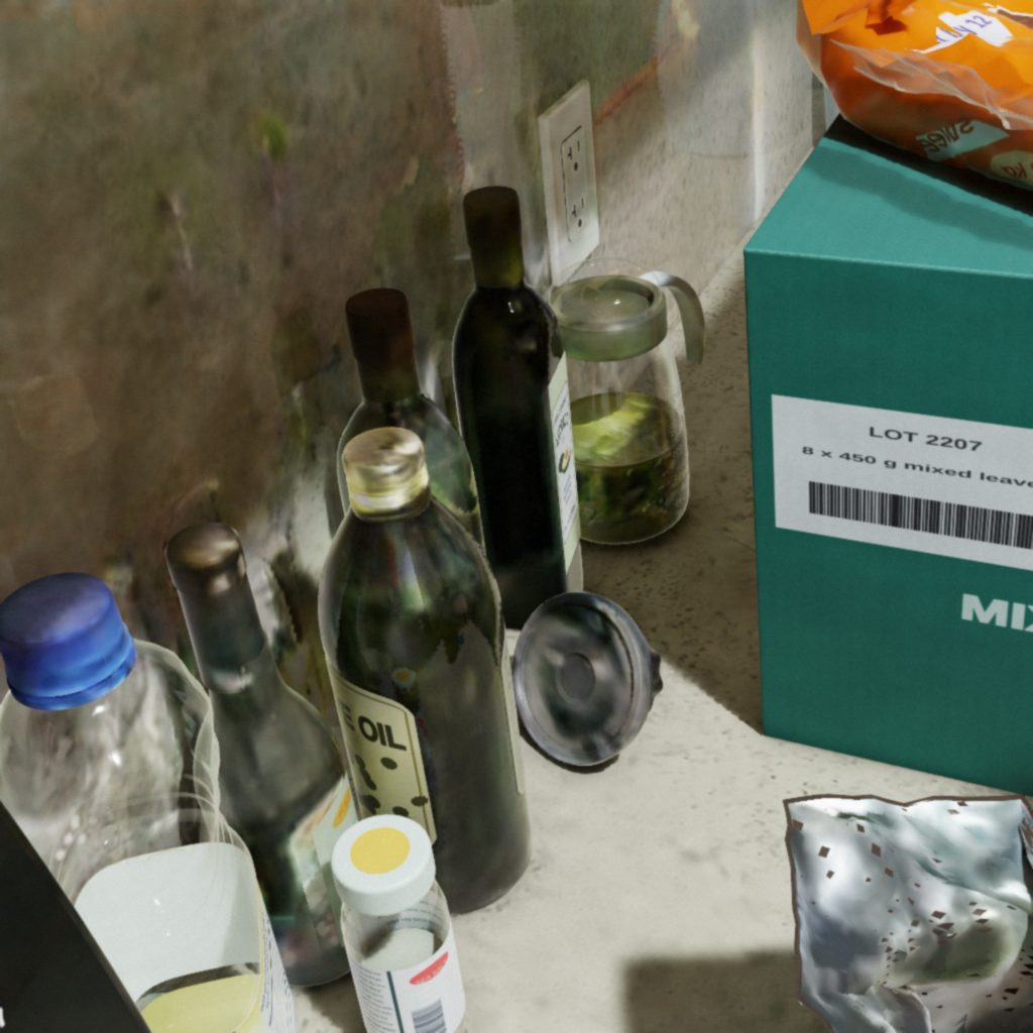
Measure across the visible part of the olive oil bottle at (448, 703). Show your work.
Real size: about 8.1 cm
Edge pixels: (339, 719), (514, 694)
Size in pixels = sqrt((514 - 339)^2 + (719 - 694)^2) = 177 px
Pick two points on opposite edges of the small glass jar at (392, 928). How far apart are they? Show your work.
Real size: about 4.5 cm
Edge pixels: (343, 938), (449, 918)
Size in pixels = sqrt((449 - 343)^2 + (938 - 918)^2) = 108 px
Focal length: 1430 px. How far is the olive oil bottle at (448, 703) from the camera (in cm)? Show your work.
Depth = focal length * real size / size in pixels = 1430 * 8.1 / 177 = 65.4 cm
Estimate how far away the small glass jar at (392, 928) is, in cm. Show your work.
Depth = focal length * real size / size in pixels = 1430 * 4.5 / 108 = 59.6 cm
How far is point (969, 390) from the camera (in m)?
0.61
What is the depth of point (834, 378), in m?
0.64
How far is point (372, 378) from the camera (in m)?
0.66
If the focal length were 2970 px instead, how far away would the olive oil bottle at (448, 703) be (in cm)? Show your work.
Depth = focal length * real size / size in pixels = 2970 * 8.1 / 177 = 135.9 cm
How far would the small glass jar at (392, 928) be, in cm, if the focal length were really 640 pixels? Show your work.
Depth = focal length * real size / size in pixels = 640 * 4.5 / 108 = 26.7 cm
